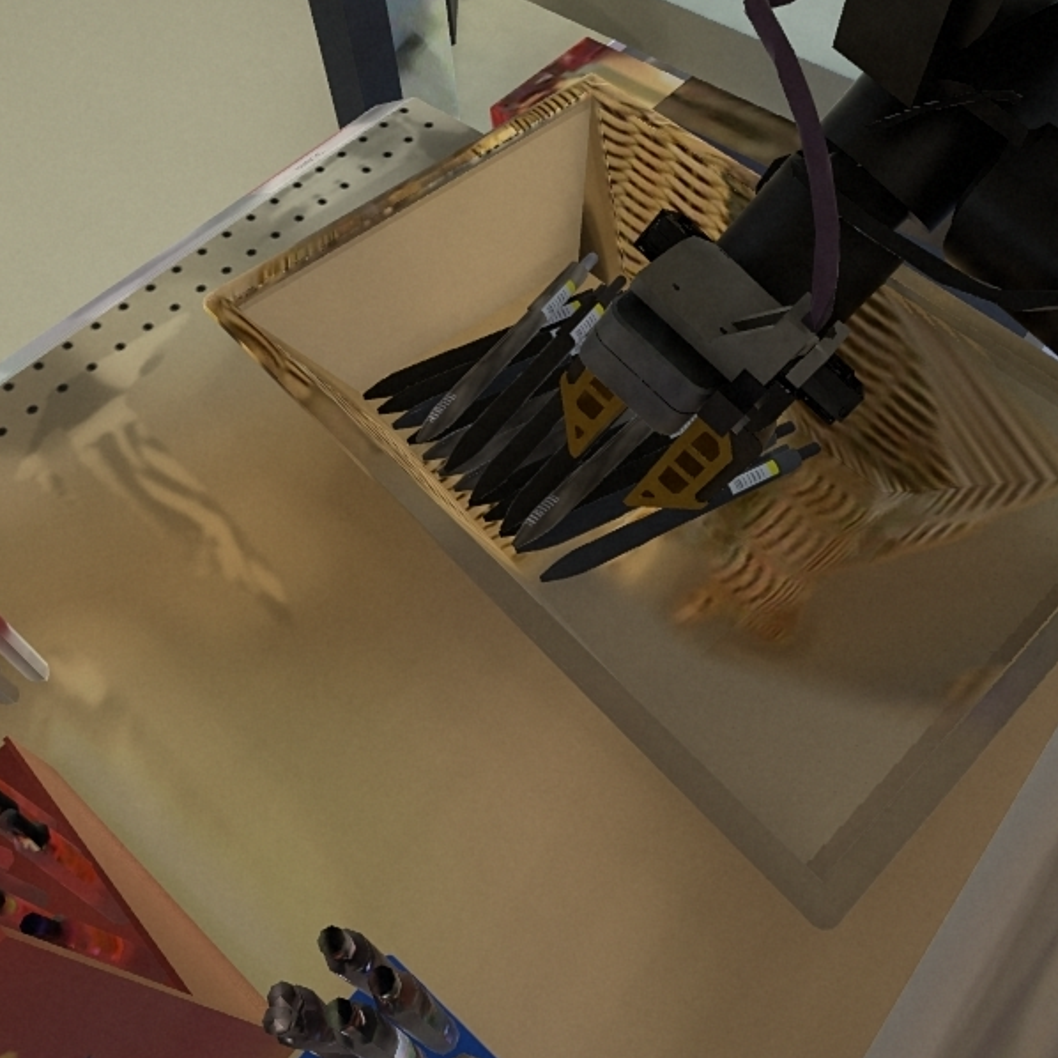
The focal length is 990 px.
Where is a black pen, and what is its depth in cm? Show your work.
Location: (611, 547)
Opposite edges: (541, 581), (817, 443)
Span in pixels = sqrt((817 - 541)^2 + (581 - 443)^2) = 309 px
True span: about 14.3 cm
Depth = focal length * true span / span in pixels = 990 * 14.3 / 309 = 45.8 cm
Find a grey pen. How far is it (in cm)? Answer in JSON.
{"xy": [552, 506], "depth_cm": 42.4}
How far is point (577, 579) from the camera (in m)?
0.428
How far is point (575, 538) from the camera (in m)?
0.439
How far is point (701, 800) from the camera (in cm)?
29.3
